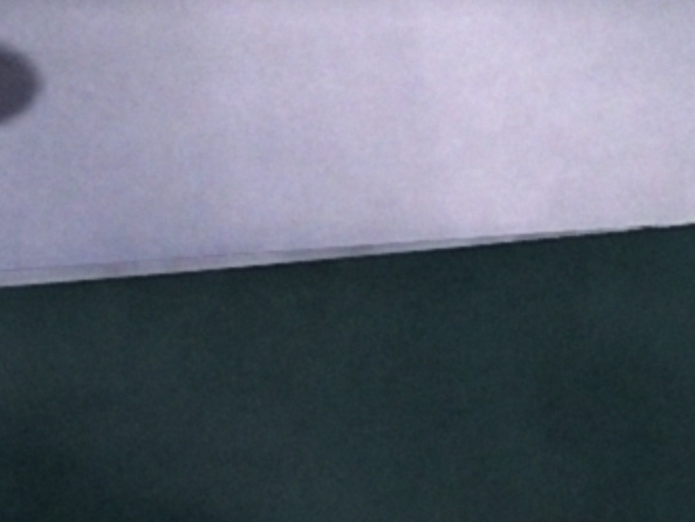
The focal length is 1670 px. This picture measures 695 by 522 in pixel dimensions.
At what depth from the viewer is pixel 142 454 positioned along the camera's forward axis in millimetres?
138

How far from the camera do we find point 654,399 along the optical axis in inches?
5.83

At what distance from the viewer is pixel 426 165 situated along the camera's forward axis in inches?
3.78

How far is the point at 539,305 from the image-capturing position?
0.468 feet

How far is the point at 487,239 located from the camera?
97 mm

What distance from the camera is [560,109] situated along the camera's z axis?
96 mm
